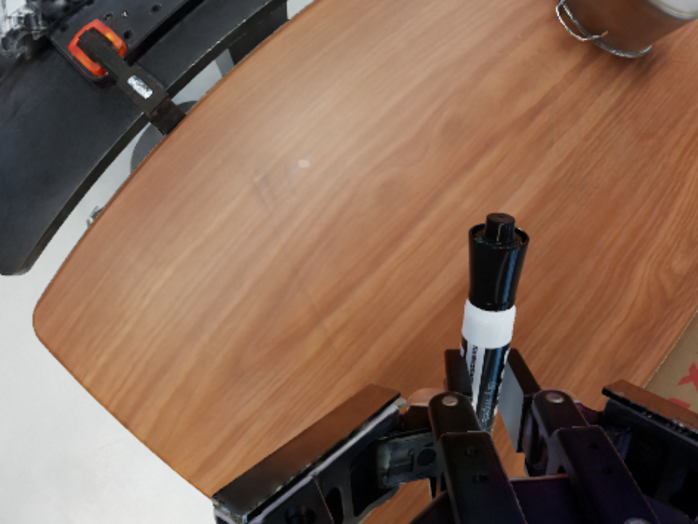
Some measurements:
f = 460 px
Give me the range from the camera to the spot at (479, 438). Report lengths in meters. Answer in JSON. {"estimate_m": 0.091}
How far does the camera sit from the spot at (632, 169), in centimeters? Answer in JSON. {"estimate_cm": 27.3}
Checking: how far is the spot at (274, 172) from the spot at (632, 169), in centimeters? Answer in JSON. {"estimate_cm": 23.8}
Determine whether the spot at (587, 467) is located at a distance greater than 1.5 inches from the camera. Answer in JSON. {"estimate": true}
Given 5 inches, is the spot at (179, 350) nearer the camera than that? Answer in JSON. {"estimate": false}
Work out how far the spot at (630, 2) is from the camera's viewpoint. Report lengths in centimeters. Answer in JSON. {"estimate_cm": 21.9}
